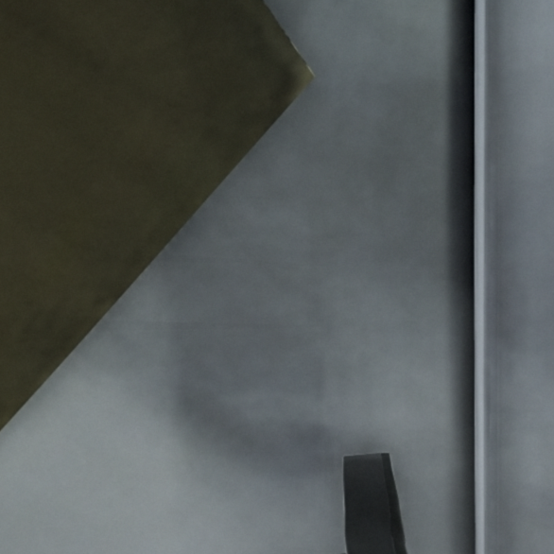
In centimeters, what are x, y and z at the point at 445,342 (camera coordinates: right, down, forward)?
(2.7, 1.1, 18.2)

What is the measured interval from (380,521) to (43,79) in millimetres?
67

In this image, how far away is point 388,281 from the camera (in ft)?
0.591

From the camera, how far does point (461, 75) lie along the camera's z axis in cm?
17.2

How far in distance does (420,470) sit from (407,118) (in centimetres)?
5.8

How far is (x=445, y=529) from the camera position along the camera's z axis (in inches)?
7.49

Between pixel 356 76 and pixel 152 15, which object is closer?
pixel 152 15

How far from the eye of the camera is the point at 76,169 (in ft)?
0.420

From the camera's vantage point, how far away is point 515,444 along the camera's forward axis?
17.4cm

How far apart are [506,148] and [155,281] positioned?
2.34 inches

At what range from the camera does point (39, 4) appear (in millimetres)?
117

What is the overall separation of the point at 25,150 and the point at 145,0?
2.2 cm

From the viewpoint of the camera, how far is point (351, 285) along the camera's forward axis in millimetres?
181

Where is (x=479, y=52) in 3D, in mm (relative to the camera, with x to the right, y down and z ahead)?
(30, -34, 166)

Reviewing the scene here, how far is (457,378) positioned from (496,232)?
0.029m

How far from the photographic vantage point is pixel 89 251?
0.134 metres

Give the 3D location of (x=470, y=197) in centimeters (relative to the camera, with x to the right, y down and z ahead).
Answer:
(3.0, -1.3, 17.6)

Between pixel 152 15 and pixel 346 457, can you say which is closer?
pixel 152 15

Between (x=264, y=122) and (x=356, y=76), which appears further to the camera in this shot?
(x=356, y=76)

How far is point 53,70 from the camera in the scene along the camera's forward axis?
0.122 meters
